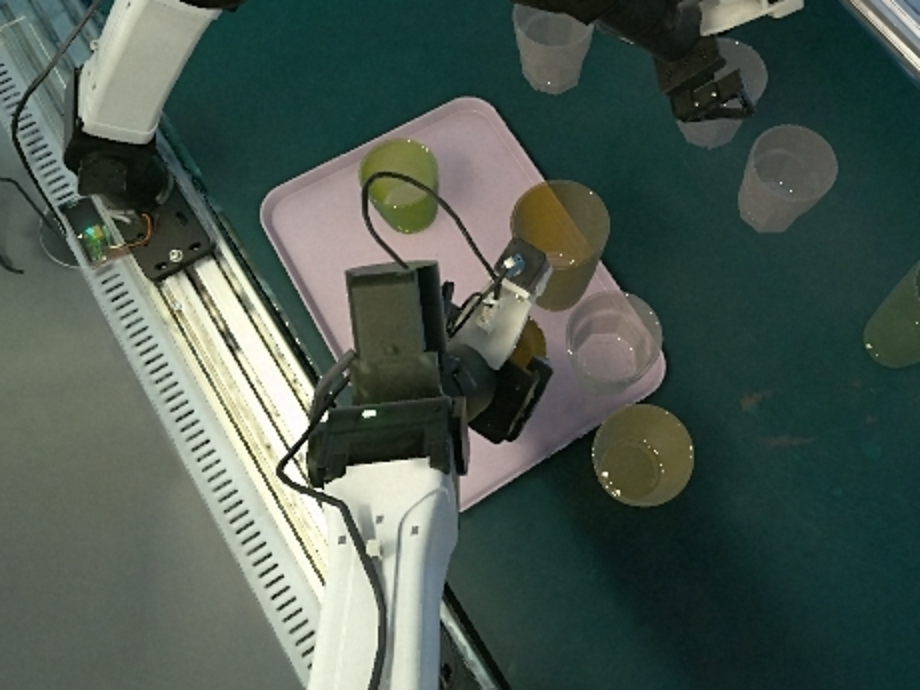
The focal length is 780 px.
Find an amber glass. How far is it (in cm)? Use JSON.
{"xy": [645, 447], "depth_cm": 72.6}
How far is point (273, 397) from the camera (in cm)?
73.8
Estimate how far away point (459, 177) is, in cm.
82.4
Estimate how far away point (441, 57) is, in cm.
87.9
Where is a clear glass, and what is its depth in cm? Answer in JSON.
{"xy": [631, 347], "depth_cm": 75.7}
